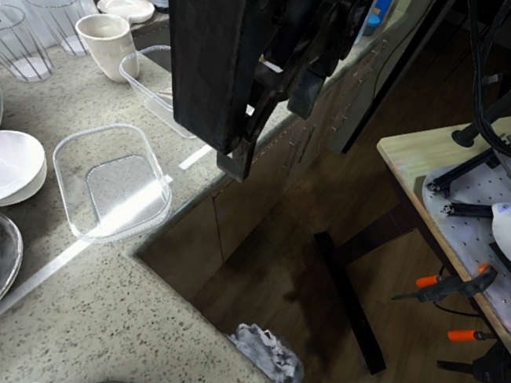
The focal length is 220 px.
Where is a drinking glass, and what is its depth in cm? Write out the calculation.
Position in the image: (53, 2)
Edge pixels: (48, 30), (81, 5)
Apparent size = sqrt((81 - 48)**2 + (30 - 5)**2) = 41 px
Actual size ~ 8.6 cm
Distance from the camera = focal length * actual size / apparent size = 220 * 8.6 / 41 = 46.1 cm
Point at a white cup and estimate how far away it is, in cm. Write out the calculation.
Position in the image: (118, 44)
Edge pixels: (93, 57), (131, 33)
Apparent size = sqrt((131 - 93)**2 + (57 - 33)**2) = 45 px
Actual size ~ 9.0 cm
Distance from the camera = focal length * actual size / apparent size = 220 * 9.0 / 45 = 44.0 cm
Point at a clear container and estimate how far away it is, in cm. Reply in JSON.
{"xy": [110, 191], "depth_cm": 37.4}
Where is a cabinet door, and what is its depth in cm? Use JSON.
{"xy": [255, 191], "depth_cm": 78.2}
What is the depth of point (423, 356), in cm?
111.1
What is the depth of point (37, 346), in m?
0.27
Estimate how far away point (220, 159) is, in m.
0.14
